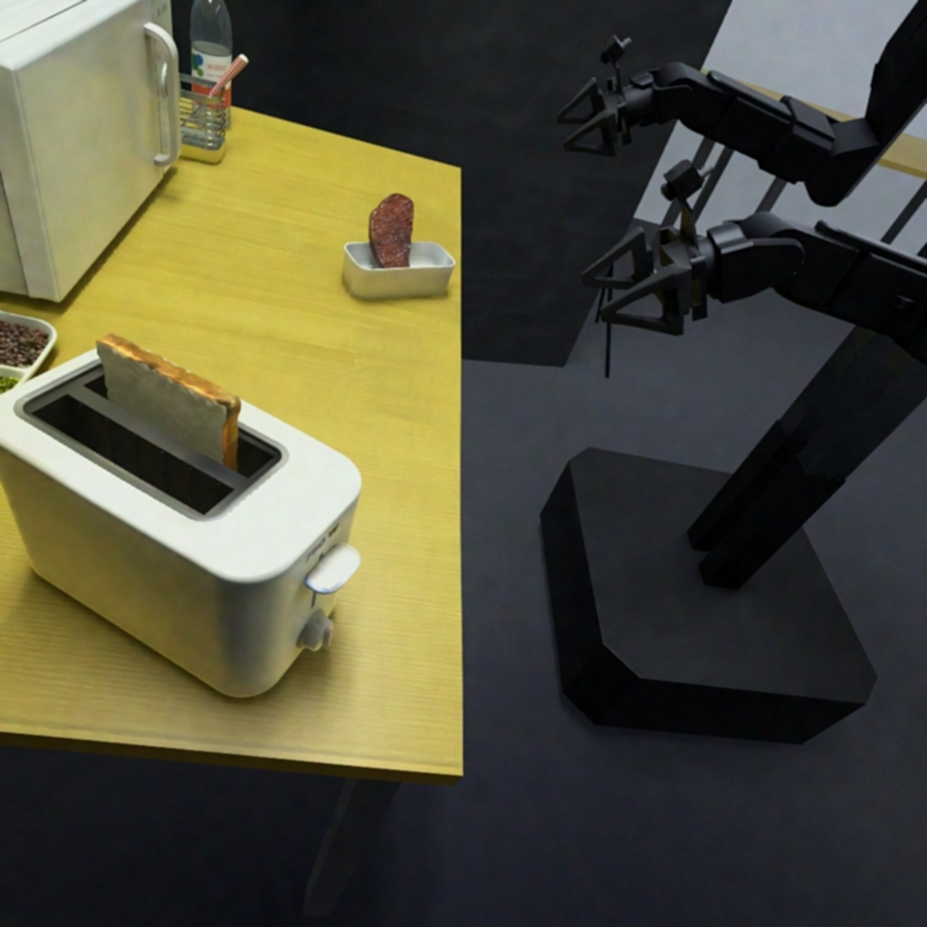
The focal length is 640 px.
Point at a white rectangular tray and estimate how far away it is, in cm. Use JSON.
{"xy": [433, 258], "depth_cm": 96.7}
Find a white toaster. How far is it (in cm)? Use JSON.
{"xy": [265, 588], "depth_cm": 37.6}
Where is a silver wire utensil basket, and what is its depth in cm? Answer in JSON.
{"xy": [197, 146], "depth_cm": 105.3}
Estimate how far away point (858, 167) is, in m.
1.03
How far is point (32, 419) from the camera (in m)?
0.40
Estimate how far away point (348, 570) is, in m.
0.43
